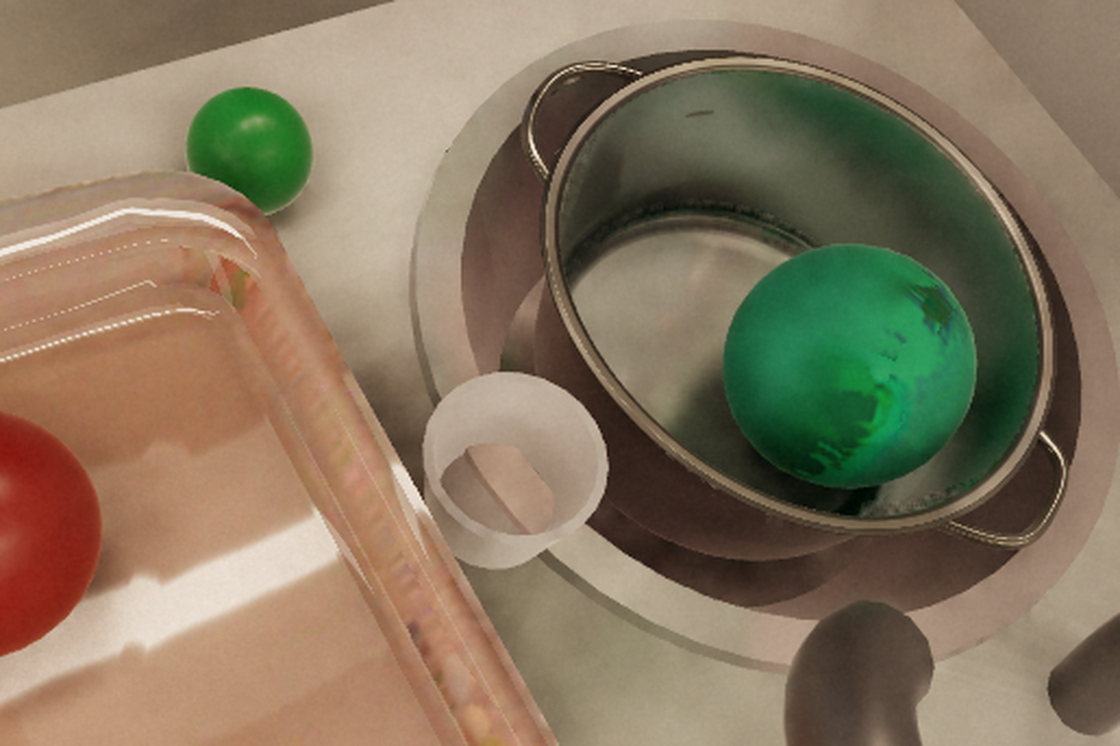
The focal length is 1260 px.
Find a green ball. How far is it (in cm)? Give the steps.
Location: (853, 355)
Opposite edges: (761, 278), (937, 454)
Apparent span = √((937 − 761)² + (454 − 278)²) = 249 px
True span ≈ 5.6 cm
Depth = focal length × true span / apparent span = 1260 × 5.6 / 249 = 28.3 cm
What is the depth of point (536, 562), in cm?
25.9
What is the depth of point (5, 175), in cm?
27.4
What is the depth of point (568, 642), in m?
0.253
